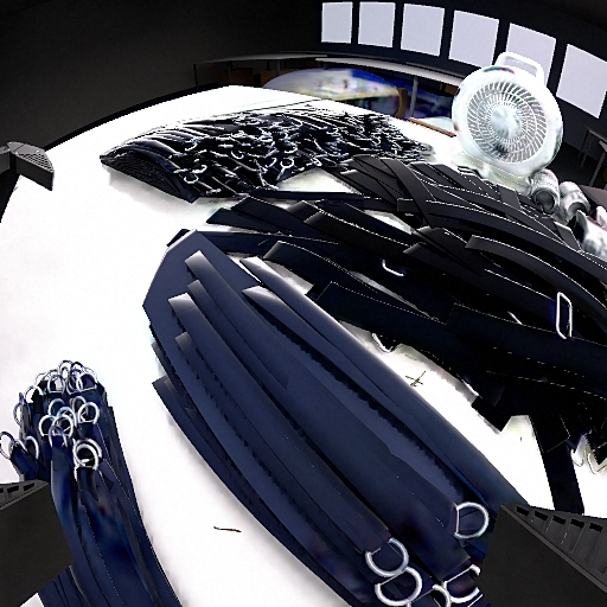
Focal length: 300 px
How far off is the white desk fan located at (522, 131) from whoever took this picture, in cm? Roughly 42.7 cm.
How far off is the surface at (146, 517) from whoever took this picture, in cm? Roughly 16.4 cm.
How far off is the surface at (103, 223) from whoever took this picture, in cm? Roughly 41.7 cm.
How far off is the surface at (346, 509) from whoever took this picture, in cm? Roughly 11.9 cm.
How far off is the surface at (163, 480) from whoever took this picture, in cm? Roughly 18.6 cm.
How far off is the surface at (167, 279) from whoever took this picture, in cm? Roughly 27.9 cm.
